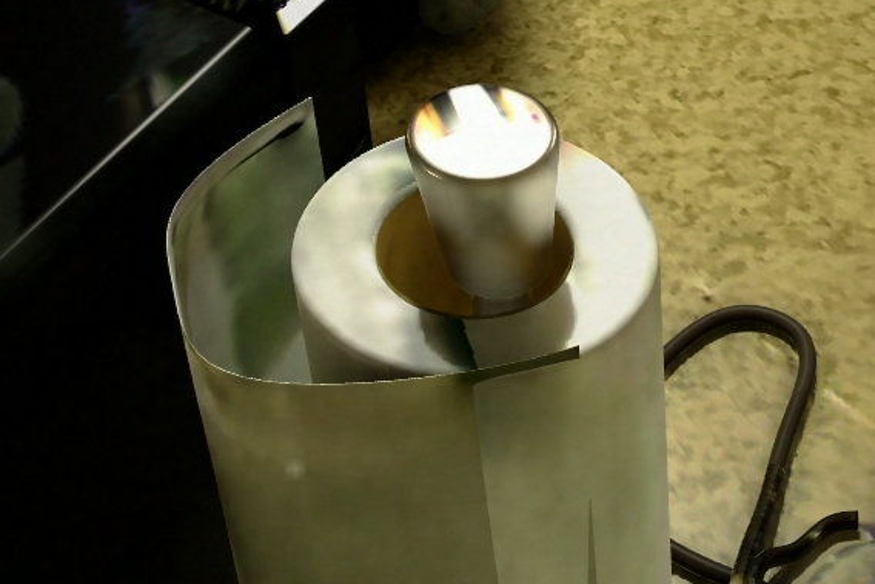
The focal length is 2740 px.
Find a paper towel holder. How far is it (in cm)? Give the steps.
Pixel: (495, 204)
Opposite edges: (464, 84), (531, 290)
Apparent size = sqrt((531 - 464)^2 + (290 - 84)^2) = 217 px
Physical size ≈ 4.8 cm
Distance = focal length * physical size / apparent size = 2740 * 4.8 / 217 = 60.6 cm
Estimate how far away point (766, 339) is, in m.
1.010
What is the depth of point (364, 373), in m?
0.600
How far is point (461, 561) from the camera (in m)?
0.629
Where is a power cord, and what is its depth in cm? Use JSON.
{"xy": [738, 315], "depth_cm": 101.2}
